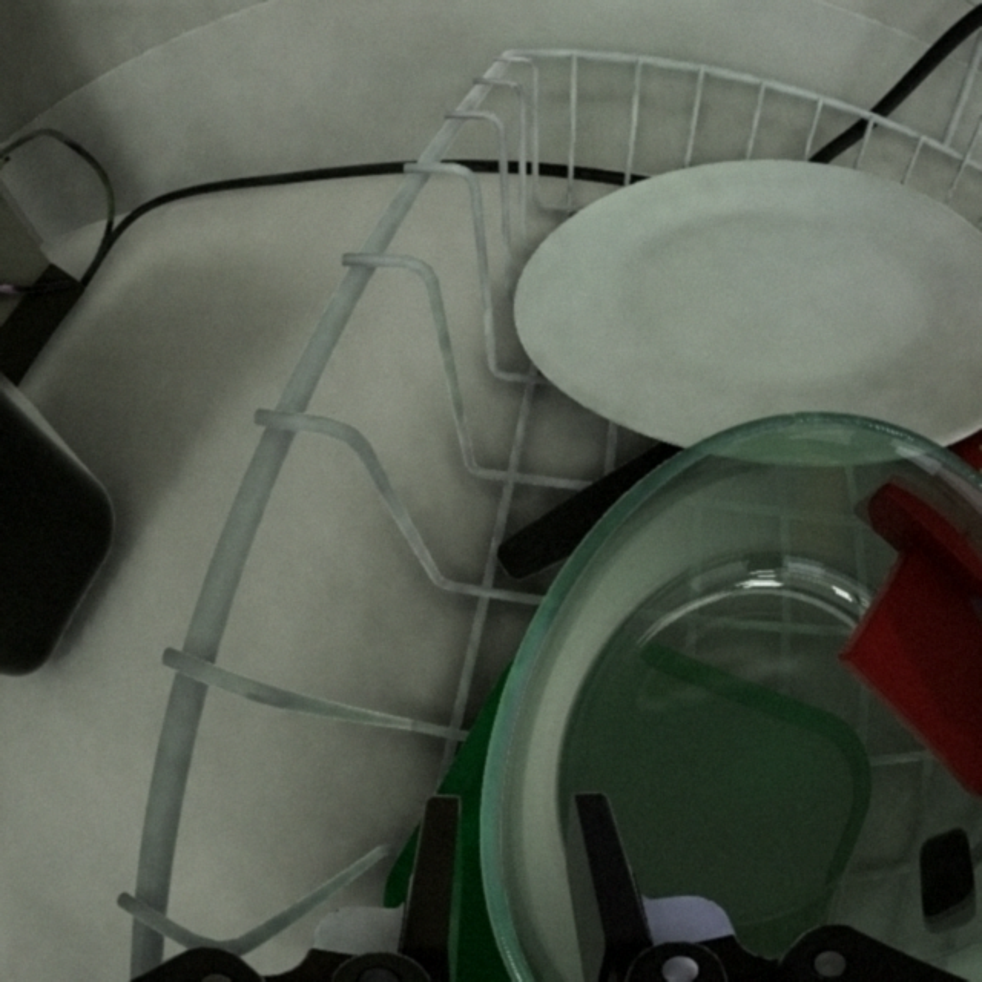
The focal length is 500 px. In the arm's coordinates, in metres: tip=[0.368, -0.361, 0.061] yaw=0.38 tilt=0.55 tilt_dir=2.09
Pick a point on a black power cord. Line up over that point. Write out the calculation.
Black power cord: at (313, 177)
Spot straight below the gripper: (521, 801)
Offset right in the picture ≈ -0.147 m
Offset up in the picture ≈ 0.377 m
Picture right, in the arm's axes = (cos(yaw), sin(yaw)) = (cos(0.38), sin(0.38)) = (0.929, 0.371)
Picture up, in the arm's axes = (-sin(yaw), cos(yaw)) = (-0.371, 0.929)
Move = offset right · picture right + offset up · picture up = -0.147 · (0.929, 0.371) + 0.377 · (-0.371, 0.929) = (-0.276, 0.296) m
Target = tip + move = (0.368, -0.361) + (-0.276, 0.296) = (0.092, -0.065) m
Distance to move = √((-0.276)² + 0.296²) = 0.405 m
Lined up to begin with (within 0.02 m)? 0.405 ≥ 0.02, so no
